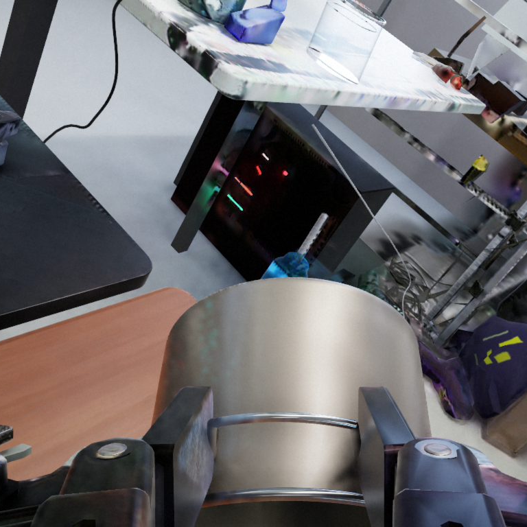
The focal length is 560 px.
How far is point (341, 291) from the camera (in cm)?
17.0
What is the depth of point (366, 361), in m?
0.16
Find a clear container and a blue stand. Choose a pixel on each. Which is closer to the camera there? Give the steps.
Clear container: pixel (348, 43), depth ~ 88.3 cm
Blue stand: pixel (262, 22), depth ~ 77.7 cm
Compare the depths: 77.7 < 88.3
Closer: blue stand
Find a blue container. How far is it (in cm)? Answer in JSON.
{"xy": [293, 259], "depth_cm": 161.3}
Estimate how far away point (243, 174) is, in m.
1.79
